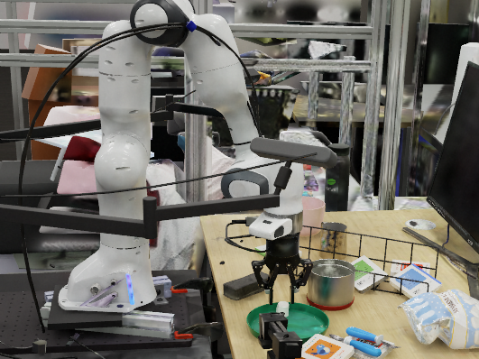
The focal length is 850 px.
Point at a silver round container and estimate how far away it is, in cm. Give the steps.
Location: (335, 293)
Edge pixels: (307, 284), (354, 285)
Size in pixels = √((354 − 307)² + (285 − 284)²) = 47 px
Real size ≈ 11.0 cm
Distance from the camera = focal length × real size / size in pixels = 850 × 11.0 / 47 = 198.9 cm
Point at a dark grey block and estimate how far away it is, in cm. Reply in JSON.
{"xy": [249, 288], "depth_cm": 204.2}
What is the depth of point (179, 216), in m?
1.485
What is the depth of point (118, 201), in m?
1.837
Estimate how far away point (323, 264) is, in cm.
206.1
